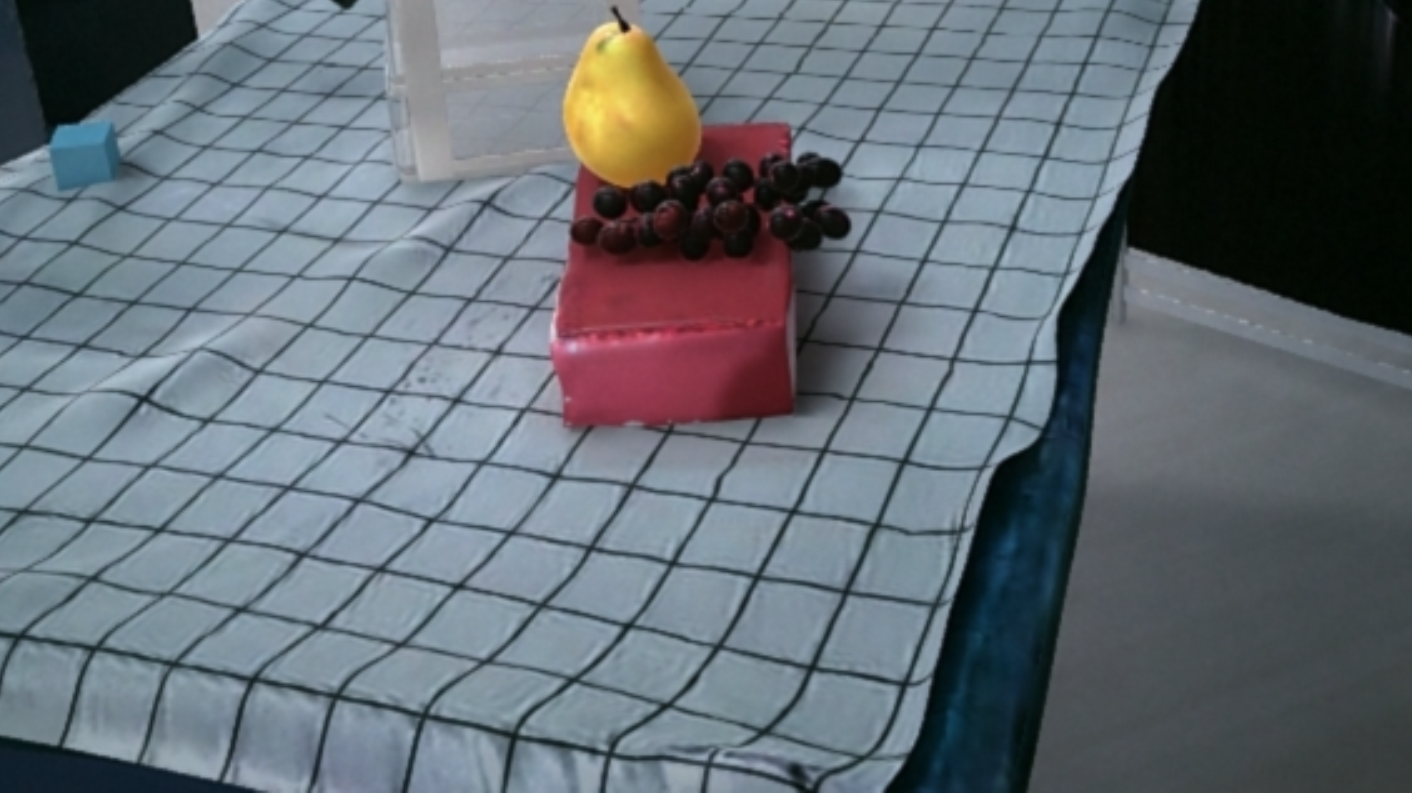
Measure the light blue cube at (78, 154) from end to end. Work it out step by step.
Actual span ~ 4.4 cm
Edge pixels: (50, 160), (117, 147)
Span in pixels = sqrt((117 - 50)**2 + (160 - 147)**2) = 68 px
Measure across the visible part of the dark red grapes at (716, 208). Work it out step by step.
Actual span ~ 12.5 cm
Edge pixels: (573, 221), (817, 200)
Span in pixels = sqrt((817 - 573)**2 + (221 - 200)**2) = 245 px
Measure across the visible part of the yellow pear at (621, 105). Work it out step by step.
Actual span ~ 6.7 cm
Edge pixels: (571, 141), (672, 70)
Span in pixels = sqrt((672 - 571)**2 + (141 - 70)**2) = 123 px
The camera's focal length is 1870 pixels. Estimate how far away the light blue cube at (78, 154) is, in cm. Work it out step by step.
Distance from the camera = focal length * actual span / span in pixels = 1870 * 4.4 / 68 = 121.0 cm
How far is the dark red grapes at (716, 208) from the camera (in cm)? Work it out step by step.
Distance from the camera = focal length * actual span / span in pixels = 1870 * 12.5 / 245 = 95.4 cm
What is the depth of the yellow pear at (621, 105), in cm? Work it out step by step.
Distance from the camera = focal length * actual span / span in pixels = 1870 * 6.7 / 123 = 101.9 cm
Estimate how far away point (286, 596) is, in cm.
79.2
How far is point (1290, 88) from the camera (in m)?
2.04
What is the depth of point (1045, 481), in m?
0.84
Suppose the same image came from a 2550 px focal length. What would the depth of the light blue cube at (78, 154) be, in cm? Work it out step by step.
Distance from the camera = focal length * actual span / span in pixels = 2550 * 4.4 / 68 = 165.0 cm
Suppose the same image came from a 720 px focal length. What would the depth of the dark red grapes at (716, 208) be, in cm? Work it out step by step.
Distance from the camera = focal length * actual span / span in pixels = 720 * 12.5 / 245 = 36.7 cm
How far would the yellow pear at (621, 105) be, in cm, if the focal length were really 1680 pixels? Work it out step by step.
Distance from the camera = focal length * actual span / span in pixels = 1680 * 6.7 / 123 = 91.5 cm
